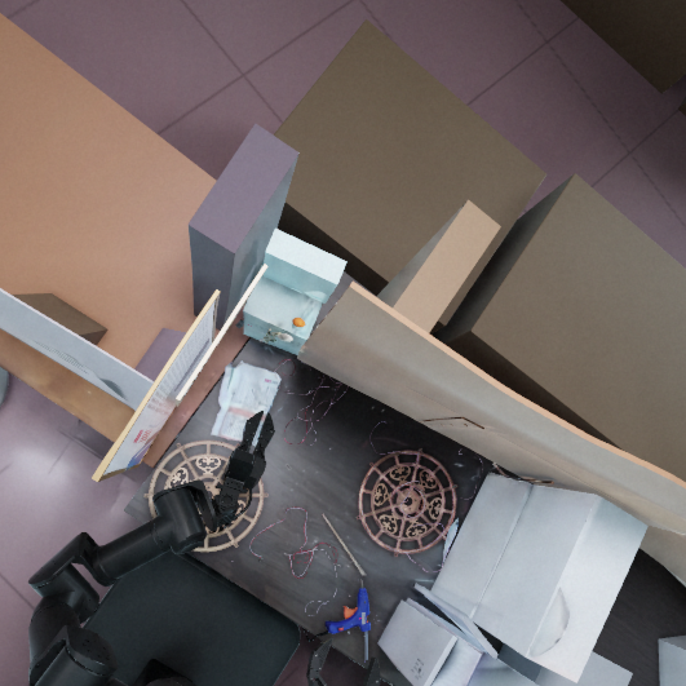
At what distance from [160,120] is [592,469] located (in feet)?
6.603

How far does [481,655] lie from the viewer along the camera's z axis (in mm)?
1101

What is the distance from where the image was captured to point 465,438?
1.292 metres

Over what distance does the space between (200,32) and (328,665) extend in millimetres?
2414

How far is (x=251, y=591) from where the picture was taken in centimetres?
136.5

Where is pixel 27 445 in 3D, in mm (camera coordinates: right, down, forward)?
(-1062, 354, 2005)

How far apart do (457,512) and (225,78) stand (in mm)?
1847

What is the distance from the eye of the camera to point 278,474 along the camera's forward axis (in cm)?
143.5

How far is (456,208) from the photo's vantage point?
1.809 metres

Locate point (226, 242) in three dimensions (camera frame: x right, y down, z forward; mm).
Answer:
(-176, -148, 945)

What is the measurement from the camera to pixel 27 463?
199.3 cm

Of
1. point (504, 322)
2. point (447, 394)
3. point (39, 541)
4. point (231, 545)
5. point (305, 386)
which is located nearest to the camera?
point (447, 394)

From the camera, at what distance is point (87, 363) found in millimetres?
1224

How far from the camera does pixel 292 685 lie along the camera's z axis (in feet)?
6.581

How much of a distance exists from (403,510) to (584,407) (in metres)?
0.631

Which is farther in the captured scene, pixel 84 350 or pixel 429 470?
pixel 429 470

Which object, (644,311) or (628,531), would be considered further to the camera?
(644,311)
